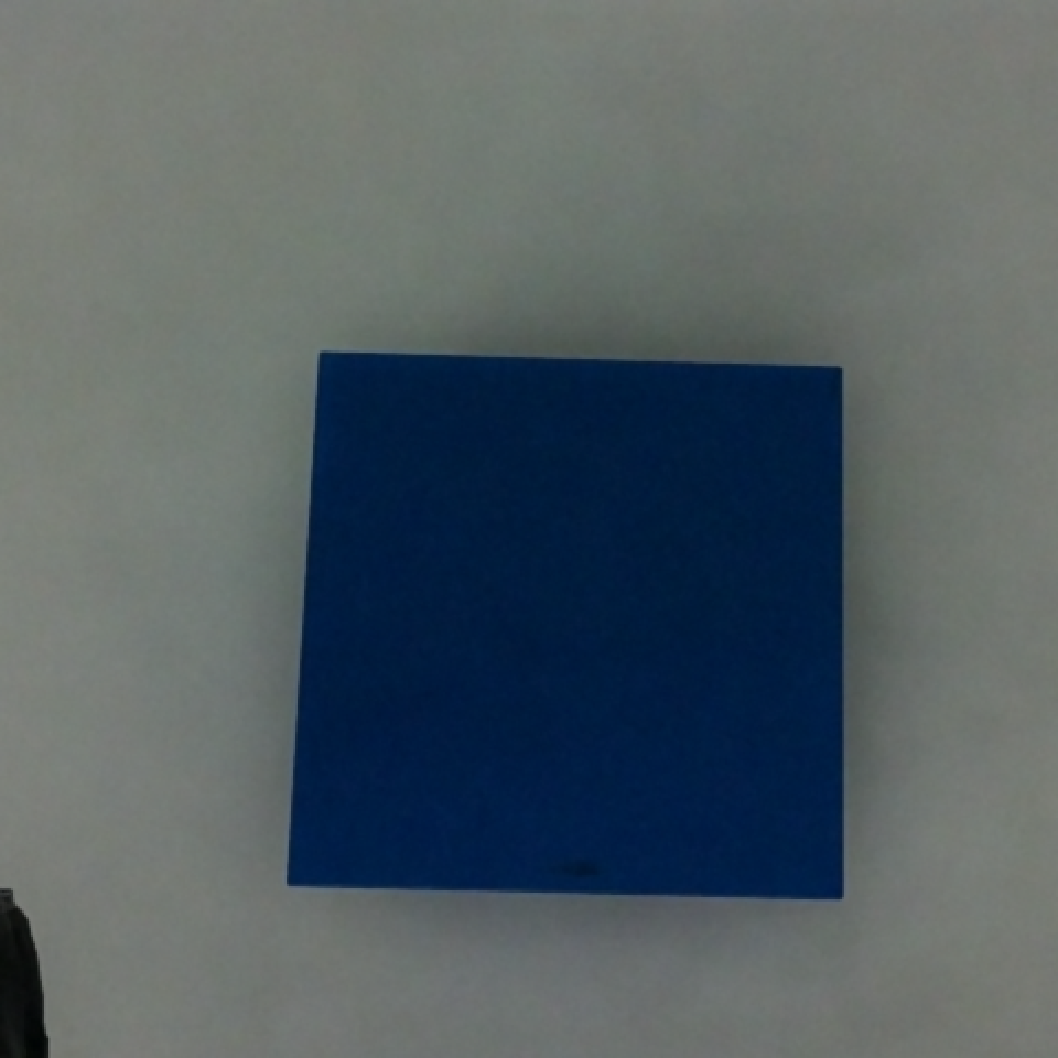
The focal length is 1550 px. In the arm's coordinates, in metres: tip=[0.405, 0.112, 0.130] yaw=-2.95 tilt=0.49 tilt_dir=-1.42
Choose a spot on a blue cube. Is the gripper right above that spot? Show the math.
Blue cube: pixel (565, 525)
Where the gripper would land: (618, 944)
Error right in the picture: about -0.006 m
Error up in the picture: about 0.042 m
Picture right, in the arm's axes = (cos(yaw), sin(yaw)) = (cos(-2.95), sin(-2.95)) = (-0.982, -0.190)
Picture up, in the arm's axes = (-sin(yaw), cos(yaw)) = (0.190, -0.982)
Move = error right * picture right + error up * picture up = -0.006 * (-0.982, -0.190) + 0.042 * (0.190, -0.982) = (0.014, -0.040) m
Target = tip + move = (0.405, 0.112) + (0.014, -0.040) = (0.419, 0.072) m
Length of the move = sqrt(0.014^2 + (-0.040)^2) = 0.042 m
Lined up (within 0.02 m)? 0.042 >= 0.02, so no
